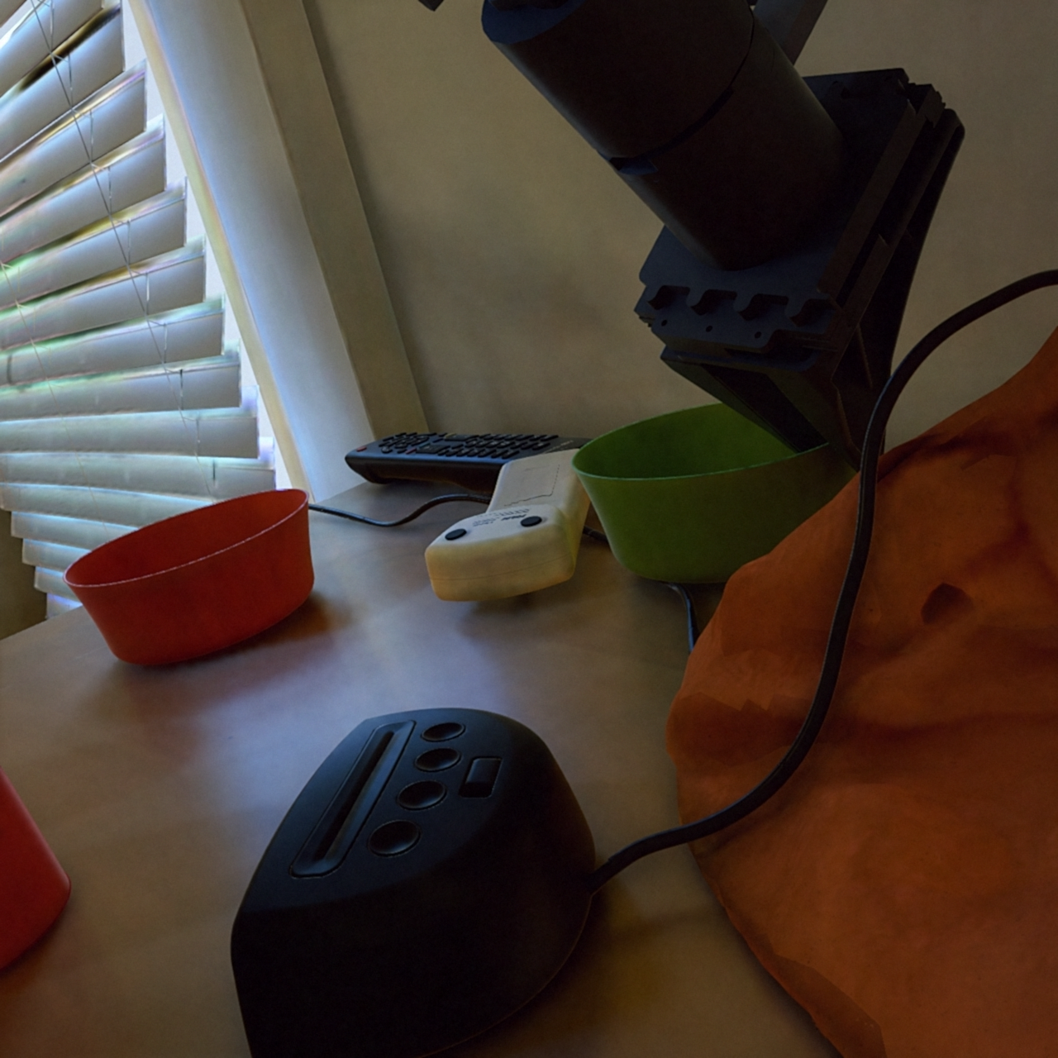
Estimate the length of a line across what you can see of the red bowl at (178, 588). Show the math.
Actual size ~ 10.3 cm
Edges: (91, 617), (309, 544)
Size in pixels = sqrt((309 - 91)**2 + (617 - 544)**2) = 230 px
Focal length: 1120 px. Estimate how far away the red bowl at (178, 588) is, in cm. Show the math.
Depth = focal length * actual size / size in pixels = 1120 * 10.3 / 230 = 50.2 cm
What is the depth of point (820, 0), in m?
0.336
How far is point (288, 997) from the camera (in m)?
0.225
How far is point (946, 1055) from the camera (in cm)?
18.2
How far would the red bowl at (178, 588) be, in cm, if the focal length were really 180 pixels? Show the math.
Depth = focal length * actual size / size in pixels = 180 * 10.3 / 230 = 8.1 cm
